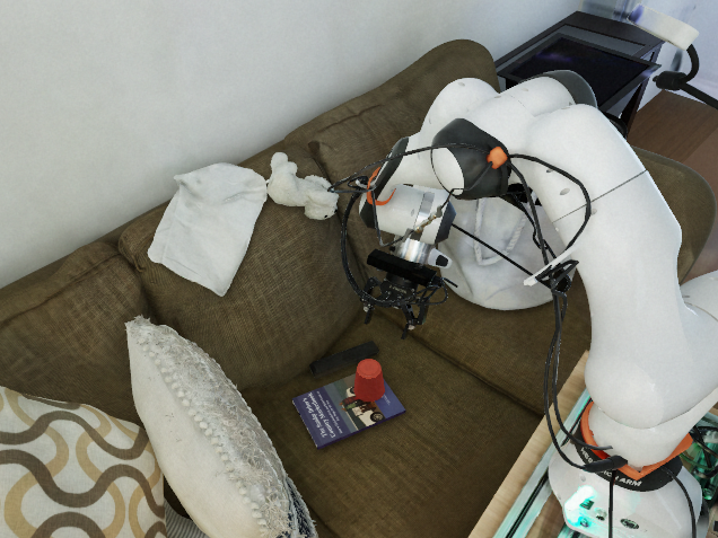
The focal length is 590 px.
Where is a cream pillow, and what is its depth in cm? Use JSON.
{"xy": [190, 437], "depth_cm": 92.2}
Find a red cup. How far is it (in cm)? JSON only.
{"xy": [371, 386], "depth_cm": 137.0}
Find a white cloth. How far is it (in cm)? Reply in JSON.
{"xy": [202, 205], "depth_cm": 130.2}
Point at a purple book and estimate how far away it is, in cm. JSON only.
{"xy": [346, 413], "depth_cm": 138.5}
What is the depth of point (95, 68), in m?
1.18
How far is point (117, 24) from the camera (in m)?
1.17
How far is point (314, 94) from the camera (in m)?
1.67
